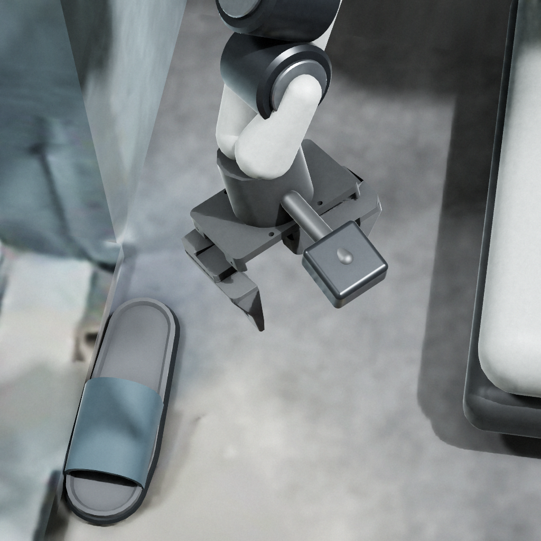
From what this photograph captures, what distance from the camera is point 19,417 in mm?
1794

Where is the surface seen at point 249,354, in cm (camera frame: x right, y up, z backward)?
(-2.1, -8.4, -184.6)

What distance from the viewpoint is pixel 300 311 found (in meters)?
1.866

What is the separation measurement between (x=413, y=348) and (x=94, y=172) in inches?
14.24

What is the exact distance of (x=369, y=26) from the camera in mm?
2021

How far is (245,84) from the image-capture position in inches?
46.64

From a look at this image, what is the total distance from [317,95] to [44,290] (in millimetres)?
738

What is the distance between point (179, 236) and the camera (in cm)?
191.0

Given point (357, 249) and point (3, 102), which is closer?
point (357, 249)

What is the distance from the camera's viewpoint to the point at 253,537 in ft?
5.768

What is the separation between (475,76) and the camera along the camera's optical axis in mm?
1986

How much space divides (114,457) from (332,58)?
523mm

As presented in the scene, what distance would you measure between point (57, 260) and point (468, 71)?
0.487 metres

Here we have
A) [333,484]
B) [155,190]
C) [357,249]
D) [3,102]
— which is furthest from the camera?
[155,190]

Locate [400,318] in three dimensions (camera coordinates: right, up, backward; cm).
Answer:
(13.0, -4.8, -185.8)

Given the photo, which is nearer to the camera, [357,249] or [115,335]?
[357,249]

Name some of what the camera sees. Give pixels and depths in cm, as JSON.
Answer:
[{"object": "grey slipper", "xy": [122, 455], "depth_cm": 175.1}]

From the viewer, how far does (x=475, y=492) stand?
1771mm
